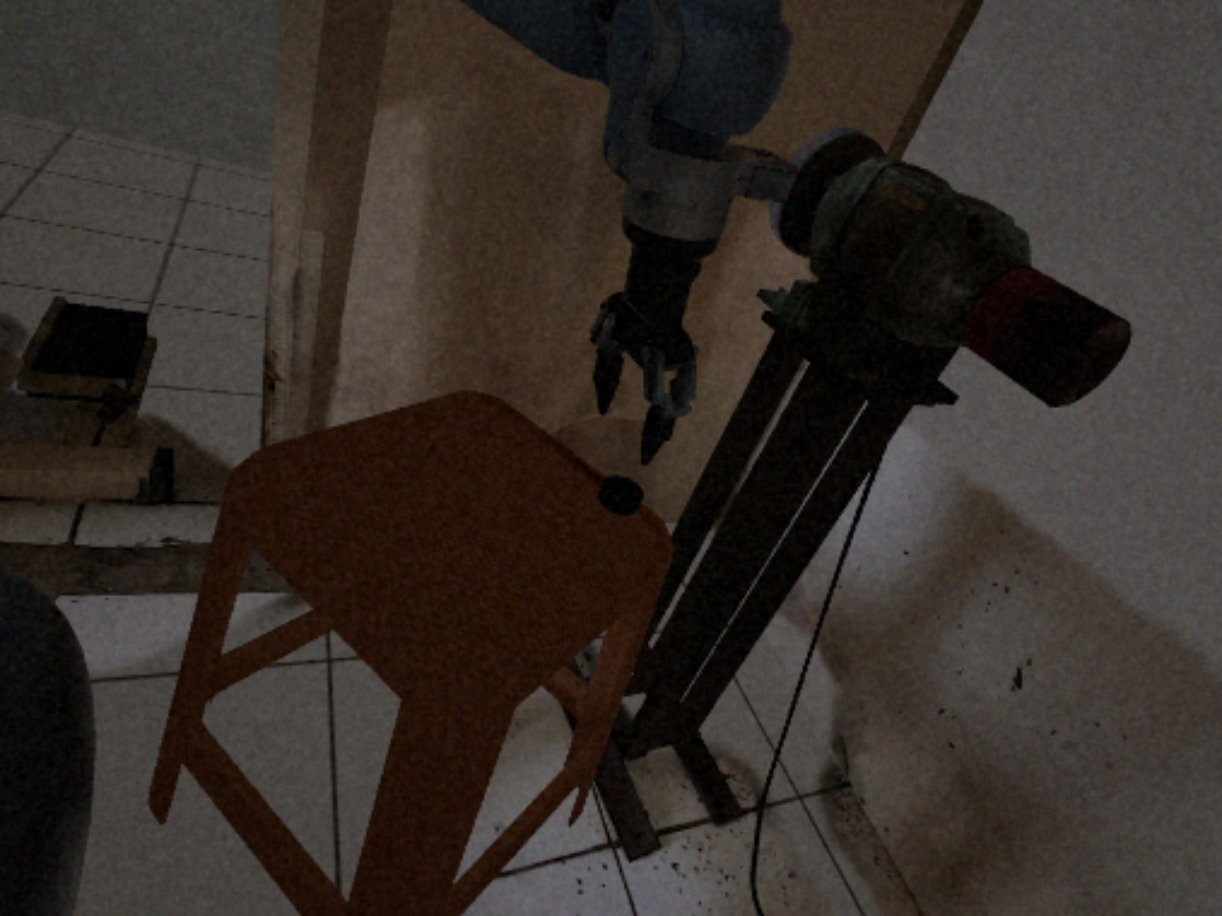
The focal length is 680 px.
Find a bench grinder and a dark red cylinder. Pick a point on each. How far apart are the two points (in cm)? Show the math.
Bench grinder: at (885, 218), depth ~ 60.5 cm
Dark red cylinder: at (1025, 326), depth ~ 52.0 cm
Offset across the image ~ 13.4 cm
Depth offset = 60.5 - 52.0 = 8.5 cm
Distance = sqrt(offset across the image**2 + depth offset**2) = sqrt(13.4**2 + 8.5**2) = 15.9 cm
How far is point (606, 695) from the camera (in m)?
0.801
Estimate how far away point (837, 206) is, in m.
0.652
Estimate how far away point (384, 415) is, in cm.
62.9
